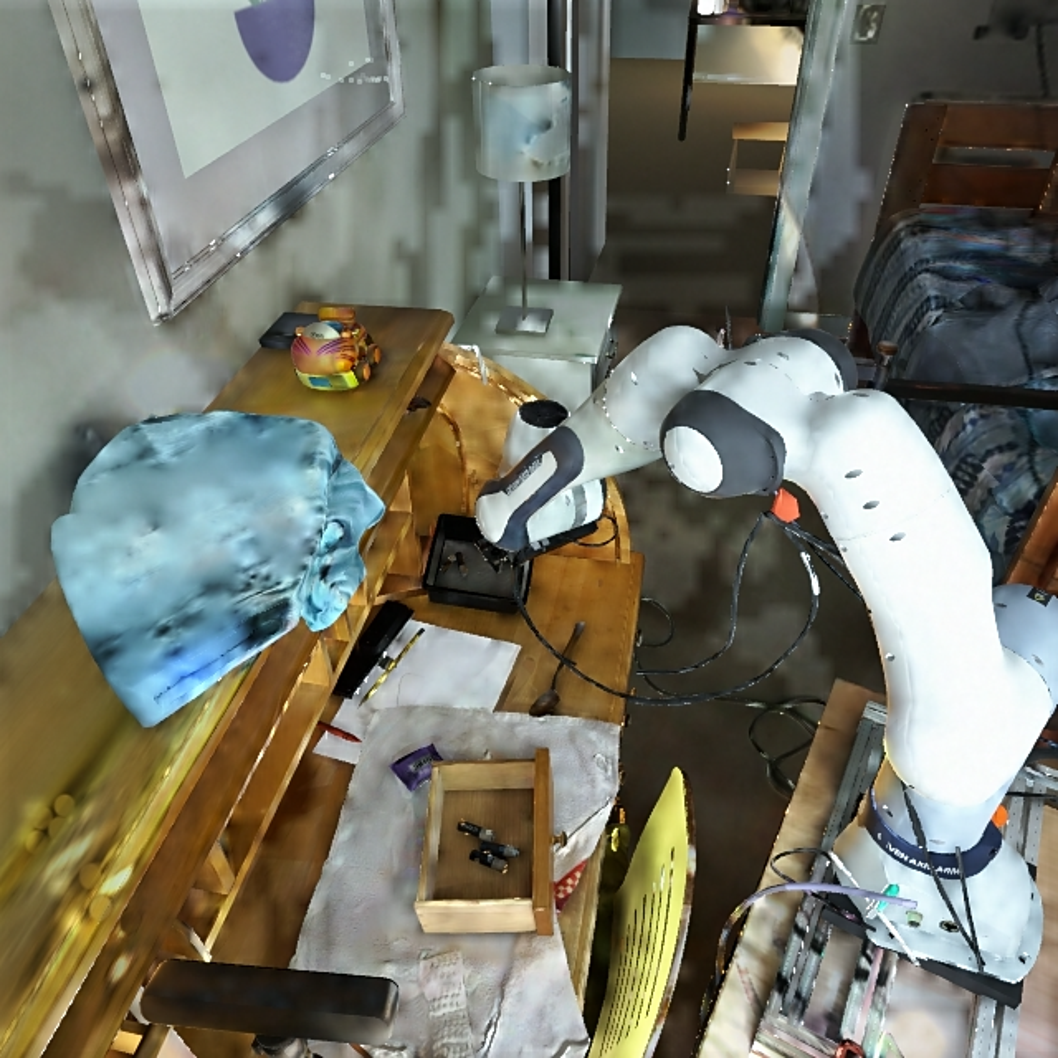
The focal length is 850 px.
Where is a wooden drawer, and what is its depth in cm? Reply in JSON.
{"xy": [528, 794], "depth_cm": 111.6}
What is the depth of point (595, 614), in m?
1.389
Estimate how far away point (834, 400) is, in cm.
73.0
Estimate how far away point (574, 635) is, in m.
1.349
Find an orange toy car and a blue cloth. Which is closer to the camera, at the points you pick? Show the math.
Orange toy car: at (326, 347), depth ≈ 109.5 cm
Blue cloth: at (240, 516), depth ≈ 80.3 cm
Depths: 80.3 < 109.5
Closer: blue cloth
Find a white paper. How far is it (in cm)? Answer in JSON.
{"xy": [485, 671], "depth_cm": 129.5}
